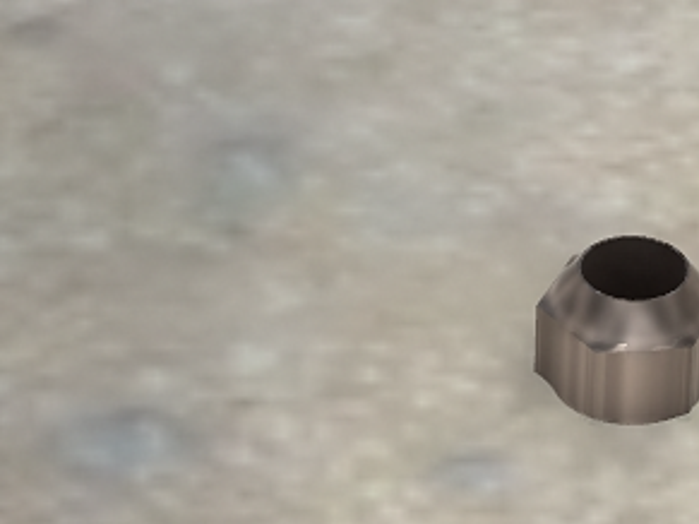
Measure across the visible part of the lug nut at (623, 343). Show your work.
Actual size ~ 2.2 cm
Edges: (576, 410), (686, 257)
Apparent size = sqrt((686 - 576)**2 + (410 - 257)**2) = 188 px
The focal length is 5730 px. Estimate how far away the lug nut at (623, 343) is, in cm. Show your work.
Depth = focal length * actual size / apparent size = 5730 * 2.2 / 188 = 67.1 cm
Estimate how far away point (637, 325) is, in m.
0.65
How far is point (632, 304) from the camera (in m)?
0.65
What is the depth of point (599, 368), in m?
0.65
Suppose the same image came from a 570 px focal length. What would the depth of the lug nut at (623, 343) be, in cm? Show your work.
Depth = focal length * actual size / apparent size = 570 * 2.2 / 188 = 6.7 cm
